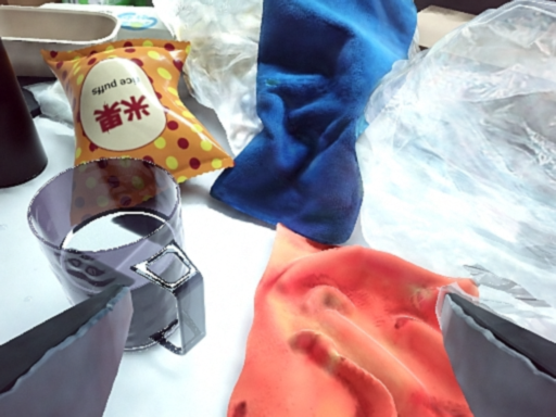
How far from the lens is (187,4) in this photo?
1.572ft

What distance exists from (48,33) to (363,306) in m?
0.532

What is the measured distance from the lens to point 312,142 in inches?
13.79

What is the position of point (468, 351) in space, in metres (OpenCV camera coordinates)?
(0.045, 0.034, 0.095)

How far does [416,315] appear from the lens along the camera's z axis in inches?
11.02

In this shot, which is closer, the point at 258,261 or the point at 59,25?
the point at 258,261

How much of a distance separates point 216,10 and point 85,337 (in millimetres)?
431

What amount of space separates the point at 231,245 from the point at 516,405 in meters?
0.268

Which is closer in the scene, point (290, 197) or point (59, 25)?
point (290, 197)

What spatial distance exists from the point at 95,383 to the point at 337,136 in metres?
0.274

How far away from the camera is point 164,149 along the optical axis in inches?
13.88

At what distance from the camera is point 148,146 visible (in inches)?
13.78

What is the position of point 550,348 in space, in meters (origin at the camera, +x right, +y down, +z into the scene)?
(0.055, 0.028, 0.082)

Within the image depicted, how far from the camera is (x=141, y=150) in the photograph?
13.76 inches

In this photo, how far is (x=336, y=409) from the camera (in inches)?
8.99

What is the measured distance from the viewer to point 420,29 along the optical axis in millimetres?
486

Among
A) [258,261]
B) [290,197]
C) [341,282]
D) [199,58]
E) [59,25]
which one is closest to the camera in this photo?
[341,282]

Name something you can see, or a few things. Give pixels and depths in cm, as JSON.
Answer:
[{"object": "clear dark cup", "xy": [130, 237], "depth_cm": 25.4}]
